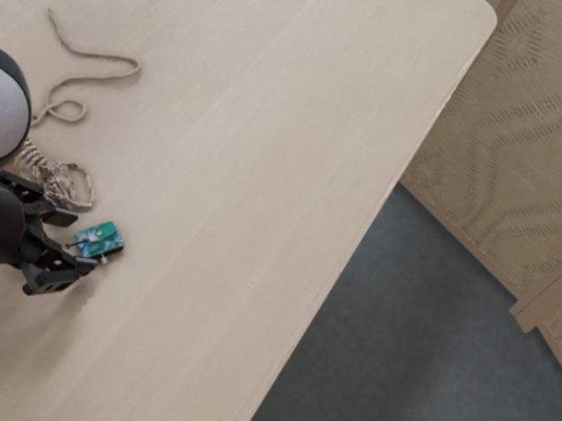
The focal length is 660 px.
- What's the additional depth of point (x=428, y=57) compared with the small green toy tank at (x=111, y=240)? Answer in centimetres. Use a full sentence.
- In this image, point (x=428, y=57) is behind the small green toy tank at (x=111, y=240) by roughly 28.8 cm.
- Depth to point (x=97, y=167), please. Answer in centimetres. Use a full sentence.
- From the viewpoint of this photo, point (x=97, y=167) is 82.9 cm away.
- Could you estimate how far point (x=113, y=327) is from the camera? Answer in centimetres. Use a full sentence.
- The camera sees point (x=113, y=327) at a depth of 73.7 cm.
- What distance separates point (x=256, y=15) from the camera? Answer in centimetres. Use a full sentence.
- The depth of point (x=256, y=15) is 101.6 cm.
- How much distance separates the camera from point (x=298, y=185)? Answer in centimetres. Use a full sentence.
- From the lens, point (x=298, y=185) is about 88.0 cm away.
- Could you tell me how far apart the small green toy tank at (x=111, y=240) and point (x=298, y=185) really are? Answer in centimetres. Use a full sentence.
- distance from the small green toy tank at (x=111, y=240) to point (x=298, y=185) is roughly 25.5 cm
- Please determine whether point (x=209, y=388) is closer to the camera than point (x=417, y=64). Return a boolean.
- true
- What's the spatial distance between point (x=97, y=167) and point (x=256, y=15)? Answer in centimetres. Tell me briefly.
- Straight-line distance, point (x=97, y=167) to point (x=256, y=15): 36.3 cm.
